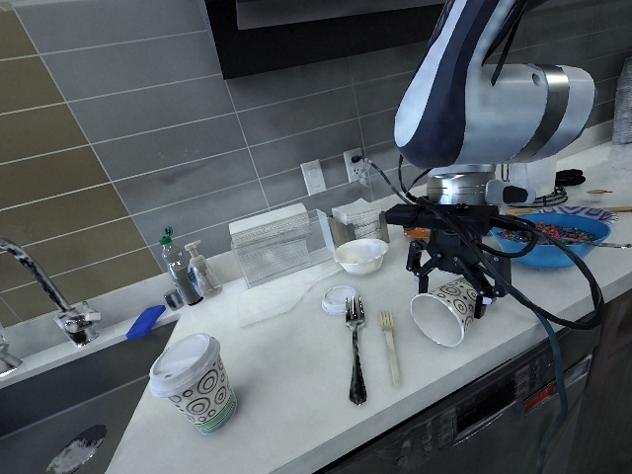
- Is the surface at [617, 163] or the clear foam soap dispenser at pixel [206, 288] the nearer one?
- The clear foam soap dispenser at pixel [206, 288]
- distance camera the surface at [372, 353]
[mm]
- 378 millimetres
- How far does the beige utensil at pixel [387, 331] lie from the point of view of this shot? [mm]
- 399 millimetres
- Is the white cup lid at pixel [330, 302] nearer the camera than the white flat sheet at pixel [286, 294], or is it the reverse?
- The white cup lid
